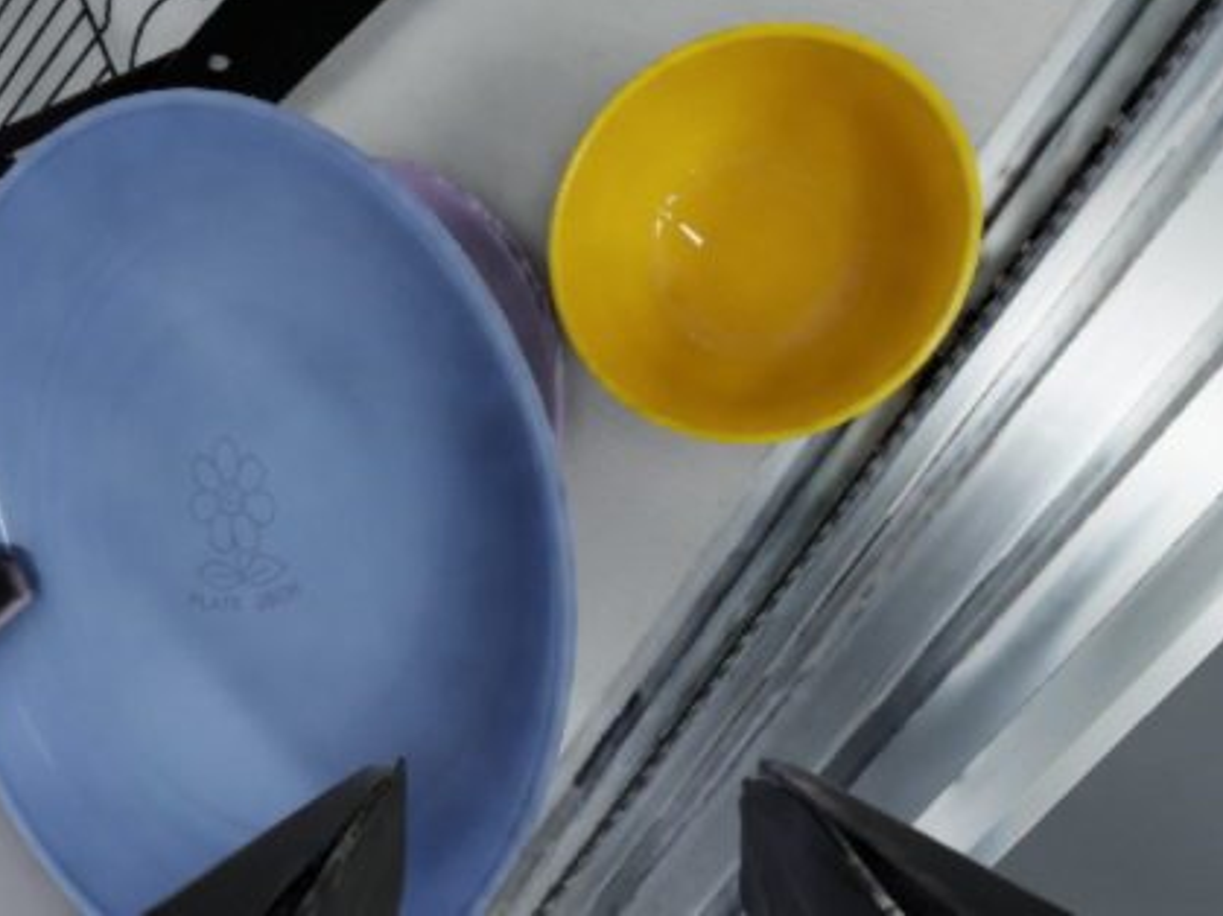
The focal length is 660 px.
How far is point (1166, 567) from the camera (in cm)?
17.7
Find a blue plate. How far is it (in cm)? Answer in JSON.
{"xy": [354, 485], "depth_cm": 15.3}
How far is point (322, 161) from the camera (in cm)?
13.3
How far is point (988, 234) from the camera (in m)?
0.216
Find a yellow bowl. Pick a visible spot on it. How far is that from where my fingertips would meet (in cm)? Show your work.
Where the fingertips would meet: at (567, 832), depth: about 6.4 cm
Yellow bowl: at (742, 307), depth: about 22.8 cm
Ahead = object depth - fingertip depth = 22.8 - 6.4 = 16.4 cm
Right of the fingertips: about 7.0 cm
Down from the fingertips: about -7.2 cm
Distance = sqrt(ahead^2 + right^2 + down^2) = sqrt(16.4^2 + 7.0^2 + (-7.2)^2) = 19.2 cm
